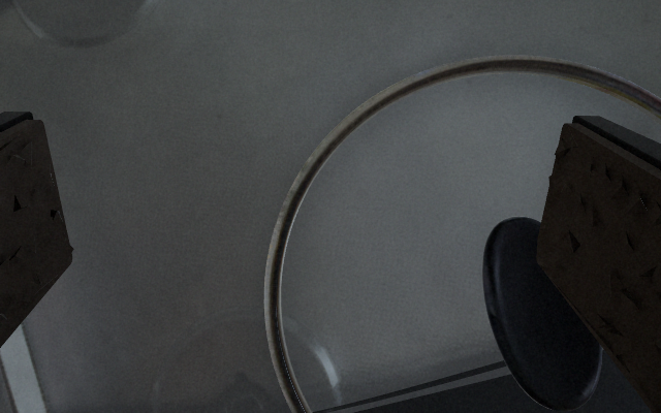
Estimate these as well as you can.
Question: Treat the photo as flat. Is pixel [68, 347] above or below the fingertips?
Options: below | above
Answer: below

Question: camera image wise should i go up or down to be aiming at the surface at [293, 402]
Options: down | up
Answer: down

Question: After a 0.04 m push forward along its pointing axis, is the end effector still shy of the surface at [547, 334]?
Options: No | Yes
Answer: Yes

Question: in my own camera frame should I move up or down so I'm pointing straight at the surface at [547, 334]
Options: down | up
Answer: down

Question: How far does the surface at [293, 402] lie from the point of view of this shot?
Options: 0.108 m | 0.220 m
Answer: 0.220 m

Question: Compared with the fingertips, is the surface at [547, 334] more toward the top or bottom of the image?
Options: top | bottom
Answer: bottom

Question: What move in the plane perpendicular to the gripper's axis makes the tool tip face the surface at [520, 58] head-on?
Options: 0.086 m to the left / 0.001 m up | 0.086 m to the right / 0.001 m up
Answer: 0.086 m to the right / 0.001 m up

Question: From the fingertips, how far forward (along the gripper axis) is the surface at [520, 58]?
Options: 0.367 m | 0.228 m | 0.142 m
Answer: 0.142 m

